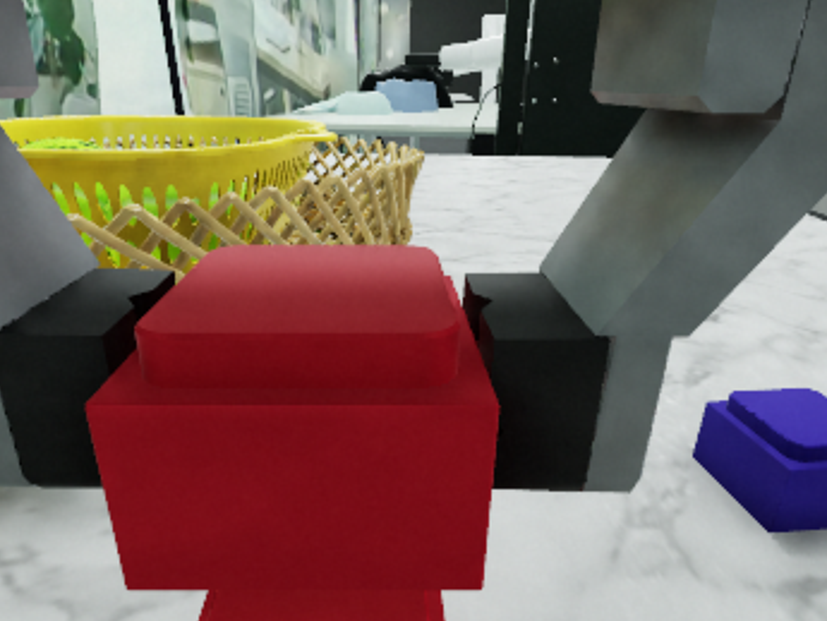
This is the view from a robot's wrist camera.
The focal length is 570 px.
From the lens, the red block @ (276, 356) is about 4.4 cm away.
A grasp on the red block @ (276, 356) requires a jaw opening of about 3.1 cm.
